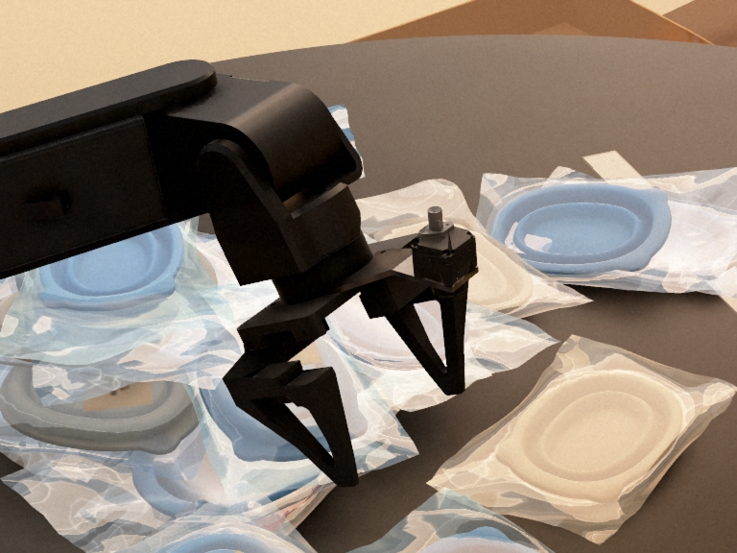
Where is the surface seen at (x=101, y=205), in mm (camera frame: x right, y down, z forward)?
(-146, -38, 979)

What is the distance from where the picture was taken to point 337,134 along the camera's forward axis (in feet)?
3.218

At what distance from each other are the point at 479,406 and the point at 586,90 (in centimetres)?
48.7

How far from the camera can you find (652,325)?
1.306 meters

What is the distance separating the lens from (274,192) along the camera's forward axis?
94.8 centimetres

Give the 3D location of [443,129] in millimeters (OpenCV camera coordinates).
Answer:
(66, -128, 1566)

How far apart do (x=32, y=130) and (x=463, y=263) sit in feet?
0.791

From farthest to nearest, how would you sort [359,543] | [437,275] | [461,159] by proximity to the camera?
[461,159]
[359,543]
[437,275]

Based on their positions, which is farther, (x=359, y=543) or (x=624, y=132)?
(x=624, y=132)

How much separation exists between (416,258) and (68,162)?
196mm

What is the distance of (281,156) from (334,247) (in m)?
0.057

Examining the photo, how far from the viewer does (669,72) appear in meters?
1.652

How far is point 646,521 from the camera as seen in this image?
44.25 inches

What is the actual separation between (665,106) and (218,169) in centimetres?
73.4

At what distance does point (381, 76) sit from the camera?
1.655 m

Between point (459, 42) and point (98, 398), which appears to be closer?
point (98, 398)

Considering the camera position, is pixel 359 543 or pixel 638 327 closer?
pixel 359 543

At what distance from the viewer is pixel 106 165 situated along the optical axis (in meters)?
0.971

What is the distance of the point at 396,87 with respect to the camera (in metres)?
1.635

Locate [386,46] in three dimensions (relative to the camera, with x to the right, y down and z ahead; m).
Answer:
(0.017, -0.218, 1.708)

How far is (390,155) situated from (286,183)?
1.899 feet

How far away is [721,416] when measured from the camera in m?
1.214

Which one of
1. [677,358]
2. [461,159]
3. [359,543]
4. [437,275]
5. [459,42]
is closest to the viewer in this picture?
[437,275]
